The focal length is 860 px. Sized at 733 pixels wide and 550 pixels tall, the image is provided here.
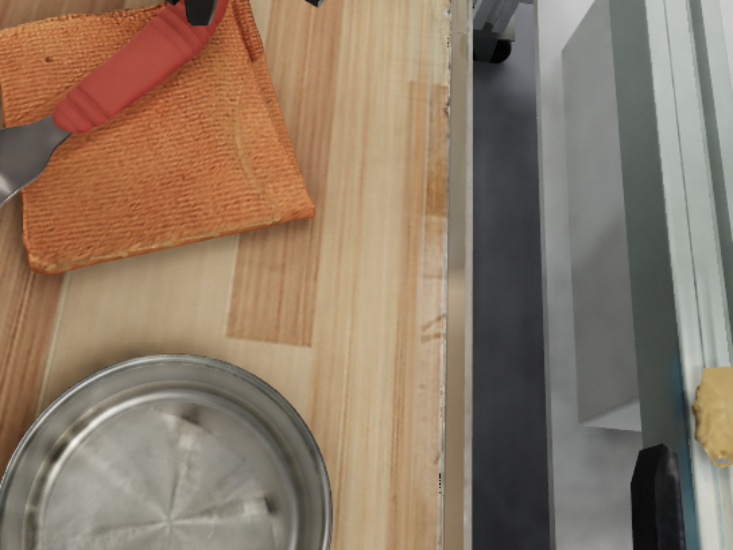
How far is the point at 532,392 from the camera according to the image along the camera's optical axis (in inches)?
33.66

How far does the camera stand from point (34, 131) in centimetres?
29.9

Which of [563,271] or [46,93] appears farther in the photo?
[563,271]

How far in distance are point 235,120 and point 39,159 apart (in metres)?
0.072

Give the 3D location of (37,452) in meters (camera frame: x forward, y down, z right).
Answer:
(0.264, 0.053, -0.100)

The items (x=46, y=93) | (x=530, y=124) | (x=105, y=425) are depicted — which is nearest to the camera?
(x=105, y=425)

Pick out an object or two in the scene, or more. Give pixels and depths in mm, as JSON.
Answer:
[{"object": "fork", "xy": [8, 150], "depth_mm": 294}, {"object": "silver metal pot", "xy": [159, 510], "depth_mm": 280}]

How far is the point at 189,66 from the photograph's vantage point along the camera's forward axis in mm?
323

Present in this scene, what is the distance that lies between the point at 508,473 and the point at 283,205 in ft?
1.895

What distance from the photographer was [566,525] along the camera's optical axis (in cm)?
64.6

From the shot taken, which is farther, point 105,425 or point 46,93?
point 46,93

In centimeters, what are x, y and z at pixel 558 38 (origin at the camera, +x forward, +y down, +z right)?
(78.5, -22.0, 17.8)

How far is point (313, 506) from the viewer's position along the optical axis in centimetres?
27.5

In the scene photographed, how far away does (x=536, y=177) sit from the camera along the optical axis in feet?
3.059

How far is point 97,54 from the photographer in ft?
1.053

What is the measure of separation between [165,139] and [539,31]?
1.819 feet

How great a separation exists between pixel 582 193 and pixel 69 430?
0.509 meters

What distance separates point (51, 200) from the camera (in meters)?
0.300
